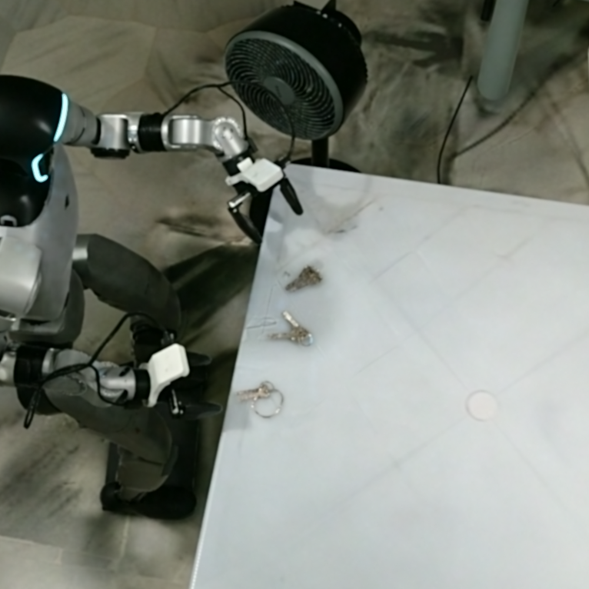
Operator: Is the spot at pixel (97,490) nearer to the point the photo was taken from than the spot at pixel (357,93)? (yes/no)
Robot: No
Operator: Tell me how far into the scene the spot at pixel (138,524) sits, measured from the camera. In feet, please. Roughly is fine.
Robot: About 9 feet
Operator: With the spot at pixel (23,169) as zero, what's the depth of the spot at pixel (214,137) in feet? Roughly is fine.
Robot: About 1 foot
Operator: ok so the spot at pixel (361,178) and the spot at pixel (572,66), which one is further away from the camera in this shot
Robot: The spot at pixel (572,66)
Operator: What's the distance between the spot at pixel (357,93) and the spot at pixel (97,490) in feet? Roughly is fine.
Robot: About 3 feet
